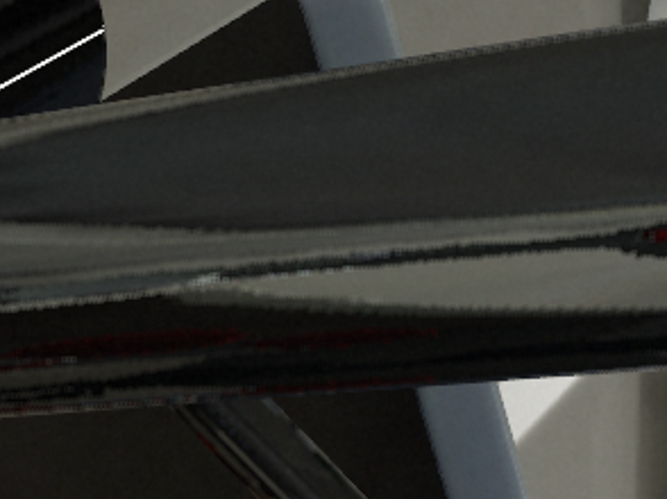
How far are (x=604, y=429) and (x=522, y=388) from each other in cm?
3.8

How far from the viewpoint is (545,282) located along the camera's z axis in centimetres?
15.2

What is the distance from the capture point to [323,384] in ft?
0.552

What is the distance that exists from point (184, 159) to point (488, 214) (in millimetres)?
25

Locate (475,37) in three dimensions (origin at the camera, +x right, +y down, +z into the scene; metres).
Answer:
(0.031, -0.046, 0.528)

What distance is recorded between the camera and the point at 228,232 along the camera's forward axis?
0.164 m

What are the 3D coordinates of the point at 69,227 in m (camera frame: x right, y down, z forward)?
(-0.018, -0.001, 0.171)

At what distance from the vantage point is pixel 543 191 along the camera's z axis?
0.151 metres

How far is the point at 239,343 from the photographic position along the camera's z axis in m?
0.166

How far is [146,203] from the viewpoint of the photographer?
16.8 centimetres

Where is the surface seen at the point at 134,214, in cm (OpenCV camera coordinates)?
(-1.4, -0.2, 16.8)

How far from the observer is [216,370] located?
17.0 cm

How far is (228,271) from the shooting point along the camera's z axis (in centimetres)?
16.4

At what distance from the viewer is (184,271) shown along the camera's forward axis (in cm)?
16.6
